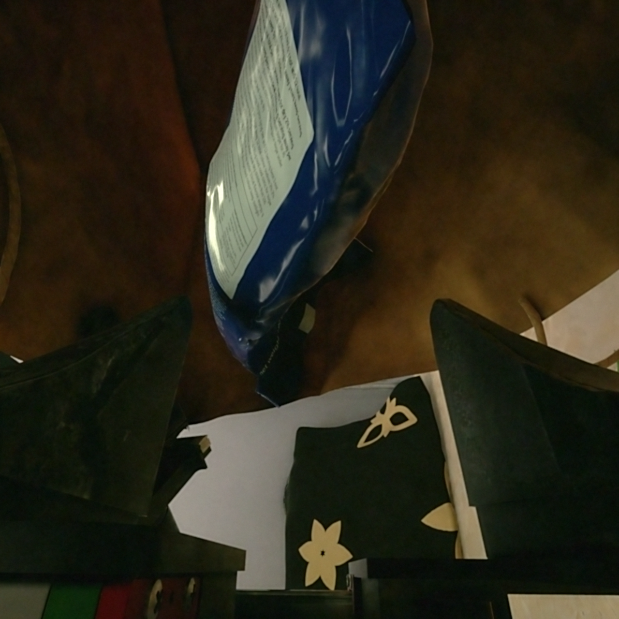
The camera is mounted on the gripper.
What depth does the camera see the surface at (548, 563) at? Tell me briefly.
About 2.7 in.
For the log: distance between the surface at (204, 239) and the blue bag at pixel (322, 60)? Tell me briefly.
About 4.0 in apart.
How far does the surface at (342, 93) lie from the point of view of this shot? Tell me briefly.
It's roughly 2.5 in from the lens.
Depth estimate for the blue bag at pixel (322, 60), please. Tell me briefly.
That's 2.8 in.
